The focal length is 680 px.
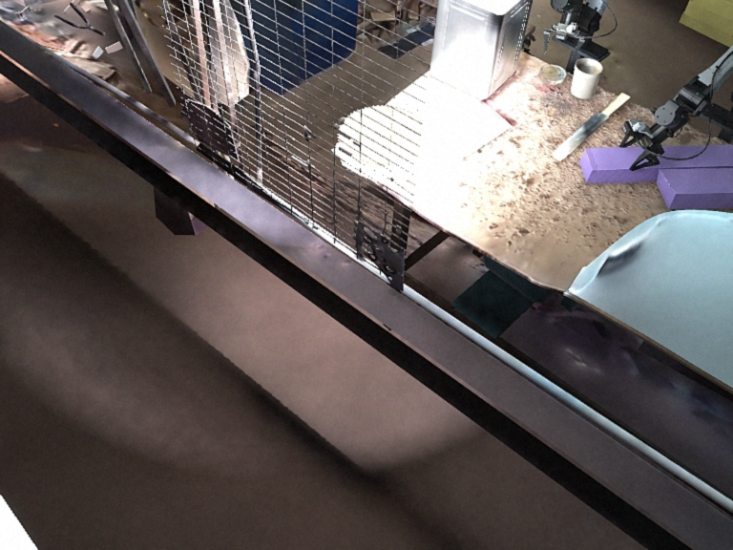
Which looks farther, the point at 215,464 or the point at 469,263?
the point at 469,263

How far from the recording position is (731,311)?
1.624m

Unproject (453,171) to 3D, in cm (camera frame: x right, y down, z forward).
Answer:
(27.4, -32.5, 212.9)

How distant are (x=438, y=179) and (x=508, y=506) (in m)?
1.179

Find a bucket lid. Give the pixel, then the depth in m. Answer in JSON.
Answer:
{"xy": [554, 74], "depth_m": 2.424}

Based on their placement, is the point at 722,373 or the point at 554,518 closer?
the point at 722,373

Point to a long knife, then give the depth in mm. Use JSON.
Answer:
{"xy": [580, 137], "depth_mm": 2234}

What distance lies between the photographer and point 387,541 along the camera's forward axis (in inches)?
90.12

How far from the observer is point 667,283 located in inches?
67.27

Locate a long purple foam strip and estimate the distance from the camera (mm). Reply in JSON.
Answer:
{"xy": [680, 189], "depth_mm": 2025}

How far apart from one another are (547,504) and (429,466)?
0.434 m

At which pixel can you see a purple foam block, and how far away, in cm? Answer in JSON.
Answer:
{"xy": [610, 161], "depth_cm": 208.3}

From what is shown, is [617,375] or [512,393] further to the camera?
[617,375]

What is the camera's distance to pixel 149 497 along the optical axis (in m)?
2.350

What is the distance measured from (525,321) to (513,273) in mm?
572

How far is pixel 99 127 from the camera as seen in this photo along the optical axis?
2.097 meters

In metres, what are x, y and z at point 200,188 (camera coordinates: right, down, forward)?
(-0.434, -0.226, 1.774)

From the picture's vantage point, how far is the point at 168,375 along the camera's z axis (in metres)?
2.662

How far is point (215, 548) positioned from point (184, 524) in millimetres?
137

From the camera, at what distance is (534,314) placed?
2.942 meters

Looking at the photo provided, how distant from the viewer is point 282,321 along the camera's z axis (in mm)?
2857
